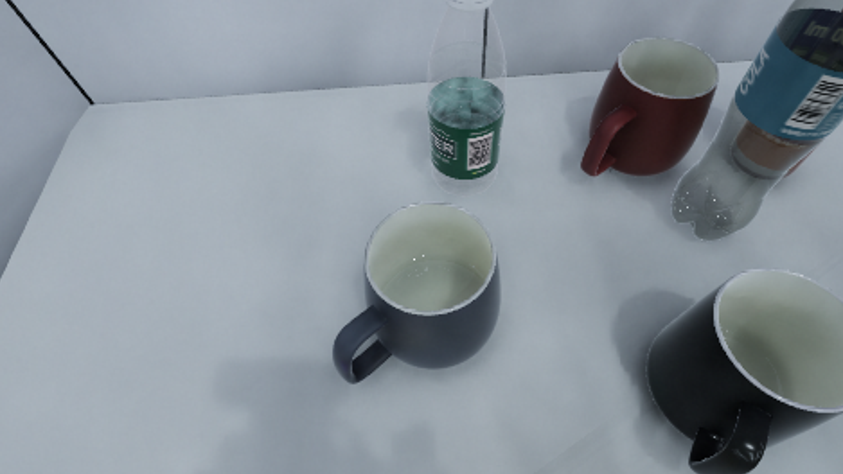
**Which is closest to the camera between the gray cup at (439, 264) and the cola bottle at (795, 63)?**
The cola bottle.

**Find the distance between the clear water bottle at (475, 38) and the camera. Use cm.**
28.6 cm.

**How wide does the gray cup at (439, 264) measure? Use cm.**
9.0 cm.

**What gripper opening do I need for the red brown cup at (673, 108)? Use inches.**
3.4 in.

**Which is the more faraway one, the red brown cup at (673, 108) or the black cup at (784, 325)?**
The red brown cup.

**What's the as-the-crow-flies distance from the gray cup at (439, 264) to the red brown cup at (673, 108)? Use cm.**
21.4 cm.

